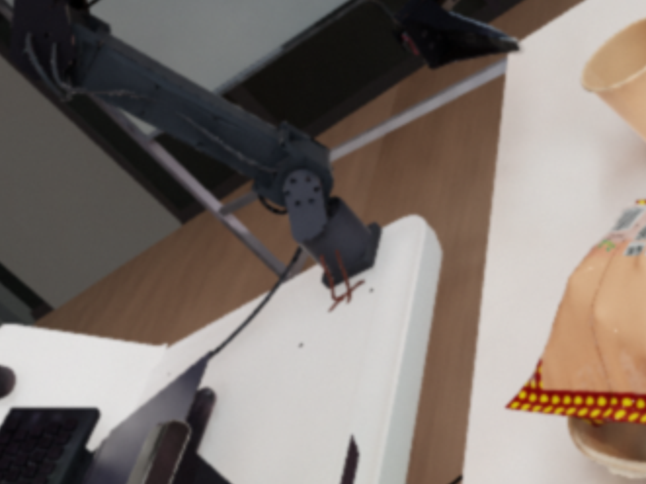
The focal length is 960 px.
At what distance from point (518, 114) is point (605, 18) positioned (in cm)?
13.5

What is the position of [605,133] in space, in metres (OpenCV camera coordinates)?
(0.239, -0.092, 0.812)

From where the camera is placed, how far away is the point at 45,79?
788 mm

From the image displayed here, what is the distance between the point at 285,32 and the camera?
2214 mm

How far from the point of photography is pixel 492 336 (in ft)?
2.391

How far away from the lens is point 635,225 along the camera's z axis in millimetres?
517

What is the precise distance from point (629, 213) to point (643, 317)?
0.282 feet

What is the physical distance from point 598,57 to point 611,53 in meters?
0.011

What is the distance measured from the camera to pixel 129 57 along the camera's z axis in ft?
2.775

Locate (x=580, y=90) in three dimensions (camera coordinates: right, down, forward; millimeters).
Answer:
(241, -142, 895)

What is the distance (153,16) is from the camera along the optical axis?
2.320 m

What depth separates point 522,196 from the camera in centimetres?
83.8

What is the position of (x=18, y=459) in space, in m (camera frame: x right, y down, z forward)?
(-0.325, 0.231, 1.033)

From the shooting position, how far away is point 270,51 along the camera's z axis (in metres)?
2.274

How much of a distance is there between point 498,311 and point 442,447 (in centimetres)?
125.8

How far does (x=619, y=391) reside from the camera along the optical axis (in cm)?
49.0
